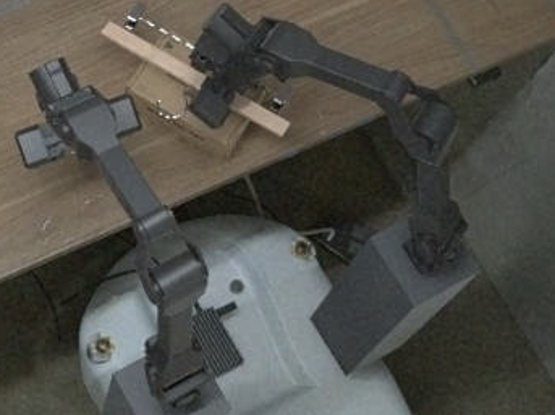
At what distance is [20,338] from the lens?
2.812 meters

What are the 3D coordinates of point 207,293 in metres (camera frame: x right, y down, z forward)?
(-0.147, 0.180, 2.592)

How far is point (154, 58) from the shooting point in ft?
6.751

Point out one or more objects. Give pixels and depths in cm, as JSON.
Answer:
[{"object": "light wooden bar", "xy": [127, 39], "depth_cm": 206.1}]

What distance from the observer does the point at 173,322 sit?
170.2 cm

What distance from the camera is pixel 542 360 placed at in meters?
3.029

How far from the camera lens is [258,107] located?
205.9cm

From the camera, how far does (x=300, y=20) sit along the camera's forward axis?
2.262 m

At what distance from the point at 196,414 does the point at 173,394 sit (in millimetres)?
106

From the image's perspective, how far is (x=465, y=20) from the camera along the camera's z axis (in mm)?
2328

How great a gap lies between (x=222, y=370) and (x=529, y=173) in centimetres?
80.6

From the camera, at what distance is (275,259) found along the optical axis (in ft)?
8.582

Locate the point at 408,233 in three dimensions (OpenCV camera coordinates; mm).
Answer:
(224, 44, 2146)
